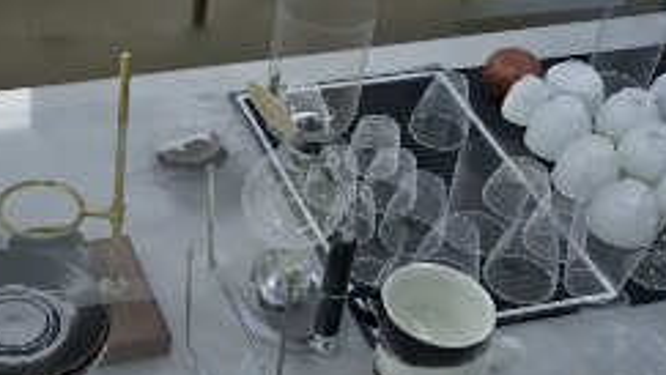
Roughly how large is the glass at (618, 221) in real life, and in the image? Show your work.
Physical size ≈ 16.3 cm
Endpoints: (591, 303), (640, 156)
Size in pixels = √((640 − 591)² + (303 − 156)²) = 155 px
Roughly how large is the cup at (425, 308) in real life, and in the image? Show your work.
Physical size ≈ 10.8 cm
Endpoints: (389, 274), (476, 355)
Size in pixels = √((476 − 389)² + (355 − 274)²) = 119 px
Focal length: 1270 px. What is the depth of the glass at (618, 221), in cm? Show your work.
Depth = focal length × physical size ÷ size in pixels = 1270 × 16.3 ÷ 155 = 133.6 cm
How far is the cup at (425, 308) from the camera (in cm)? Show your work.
Depth = focal length × physical size ÷ size in pixels = 1270 × 10.8 ÷ 119 = 115.3 cm
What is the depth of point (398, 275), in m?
1.174
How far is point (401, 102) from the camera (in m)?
1.610
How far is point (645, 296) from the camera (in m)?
1.370
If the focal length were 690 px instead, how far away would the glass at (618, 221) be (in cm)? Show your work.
Depth = focal length × physical size ÷ size in pixels = 690 × 16.3 ÷ 155 = 72.6 cm
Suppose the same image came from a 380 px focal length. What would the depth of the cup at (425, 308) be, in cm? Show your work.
Depth = focal length × physical size ÷ size in pixels = 380 × 10.8 ÷ 119 = 34.5 cm
